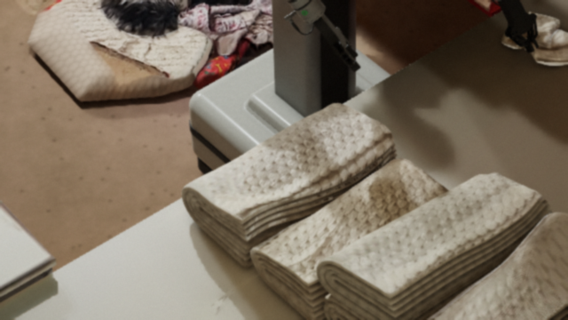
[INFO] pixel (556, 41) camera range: 4.80 m
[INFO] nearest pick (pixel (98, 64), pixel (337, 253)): pixel (337, 253)
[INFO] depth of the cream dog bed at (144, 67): 5.97 m
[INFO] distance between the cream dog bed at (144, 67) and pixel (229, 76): 0.44 m
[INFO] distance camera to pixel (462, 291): 4.13 m
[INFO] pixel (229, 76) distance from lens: 5.62 m
